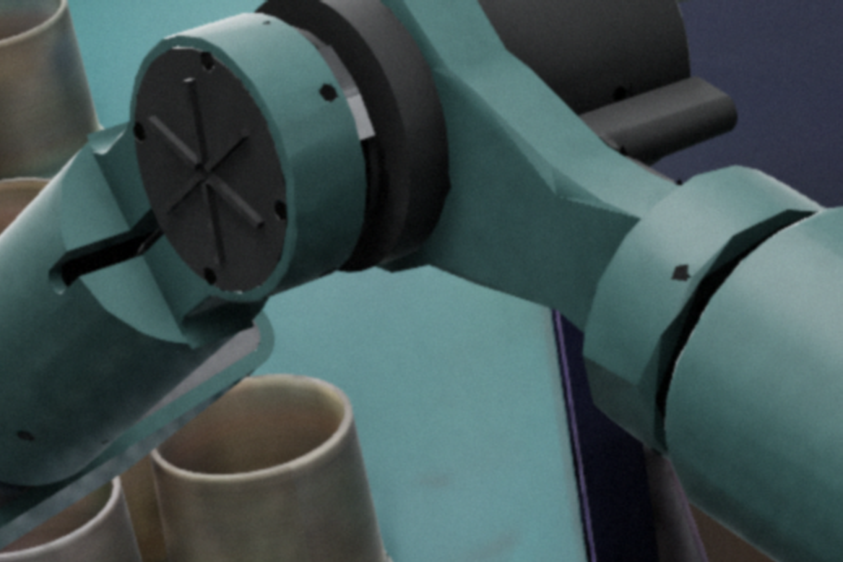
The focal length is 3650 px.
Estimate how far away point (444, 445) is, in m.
1.09
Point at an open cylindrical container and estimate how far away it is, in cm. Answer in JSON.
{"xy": [291, 479], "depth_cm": 97.7}
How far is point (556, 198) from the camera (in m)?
0.65
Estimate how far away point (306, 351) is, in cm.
116.3
